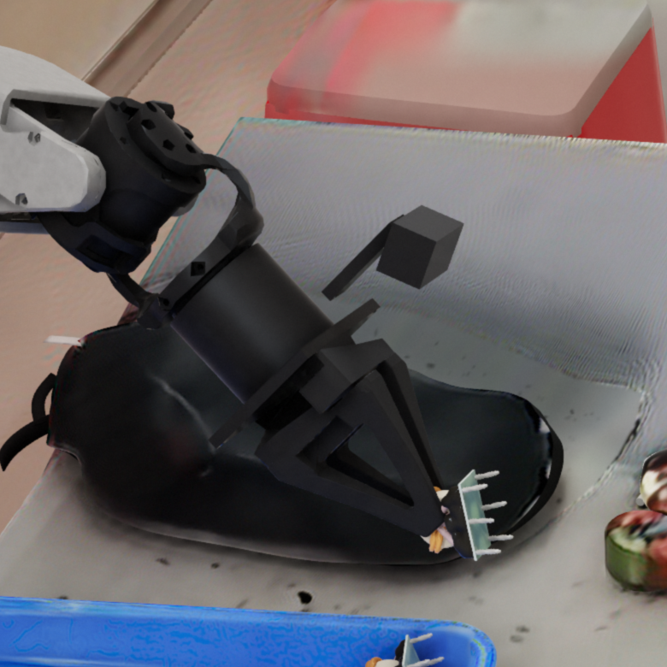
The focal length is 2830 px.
* **estimated depth of the spot at pixel <224, 565>:** 1.51 m.
* **depth to the spot at pixel <317, 38>:** 2.75 m.
* **lens-to-coil component at <464, 524> distance:** 1.30 m.
* **which farther the spot at pixel <579, 240> or the spot at pixel <32, 115>:** The spot at pixel <579, 240>.
* **the spot at pixel <171, 371> camera distance:** 1.54 m.
* **3D dist the coil component at <464, 524> to the spot at pixel <210, 341>:** 0.14 m.
